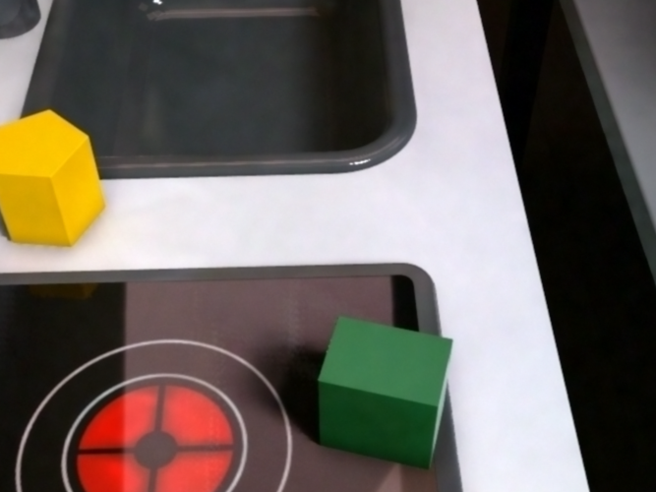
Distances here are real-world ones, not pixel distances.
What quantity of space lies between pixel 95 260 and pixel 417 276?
0.13 meters

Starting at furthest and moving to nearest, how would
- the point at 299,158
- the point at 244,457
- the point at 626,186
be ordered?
the point at 626,186, the point at 299,158, the point at 244,457

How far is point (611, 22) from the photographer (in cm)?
69.0

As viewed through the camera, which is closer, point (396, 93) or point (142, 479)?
point (142, 479)

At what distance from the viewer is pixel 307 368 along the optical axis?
13.49 inches

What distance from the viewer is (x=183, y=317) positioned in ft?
1.18

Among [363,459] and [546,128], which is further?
[546,128]

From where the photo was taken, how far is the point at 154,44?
581 millimetres

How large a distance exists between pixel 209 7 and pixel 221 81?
0.232ft

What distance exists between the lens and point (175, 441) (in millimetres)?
323

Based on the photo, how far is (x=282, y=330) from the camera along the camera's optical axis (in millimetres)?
354

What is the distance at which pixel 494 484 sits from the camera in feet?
1.04

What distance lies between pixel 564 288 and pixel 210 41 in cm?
63.4

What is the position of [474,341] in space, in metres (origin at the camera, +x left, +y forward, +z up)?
(-0.054, 0.355, -0.035)

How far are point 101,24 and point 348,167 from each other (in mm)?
202

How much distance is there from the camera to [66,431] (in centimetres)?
32.6

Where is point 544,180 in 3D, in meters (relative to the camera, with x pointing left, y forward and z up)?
(-0.272, 1.210, 0.082)
